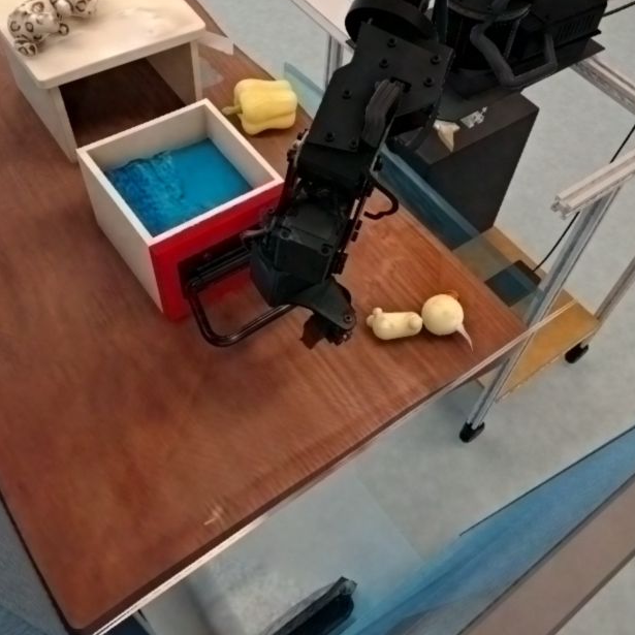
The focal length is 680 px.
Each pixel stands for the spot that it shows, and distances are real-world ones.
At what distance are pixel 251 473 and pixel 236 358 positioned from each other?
0.304 feet

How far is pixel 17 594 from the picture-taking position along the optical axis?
0.345 metres

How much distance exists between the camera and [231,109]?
64.5 centimetres

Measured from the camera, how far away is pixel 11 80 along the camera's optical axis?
687mm

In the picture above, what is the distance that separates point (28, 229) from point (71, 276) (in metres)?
0.065

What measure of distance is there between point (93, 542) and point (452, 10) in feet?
1.788

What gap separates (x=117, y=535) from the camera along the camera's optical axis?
0.447 metres

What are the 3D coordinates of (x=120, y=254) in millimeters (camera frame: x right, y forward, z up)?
(-164, 572, 53)

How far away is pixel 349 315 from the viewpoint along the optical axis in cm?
41.5

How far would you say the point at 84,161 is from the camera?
51.2cm

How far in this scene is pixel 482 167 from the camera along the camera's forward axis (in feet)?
3.692

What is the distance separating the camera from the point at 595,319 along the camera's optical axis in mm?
1239

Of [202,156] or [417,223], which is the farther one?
[417,223]

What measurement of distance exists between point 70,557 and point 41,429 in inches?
3.71

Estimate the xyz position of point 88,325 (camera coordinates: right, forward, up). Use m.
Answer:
(-0.177, 0.534, -0.006)

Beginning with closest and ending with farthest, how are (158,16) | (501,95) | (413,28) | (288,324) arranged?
1. (413,28)
2. (288,324)
3. (158,16)
4. (501,95)

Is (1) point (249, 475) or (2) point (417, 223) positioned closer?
(1) point (249, 475)
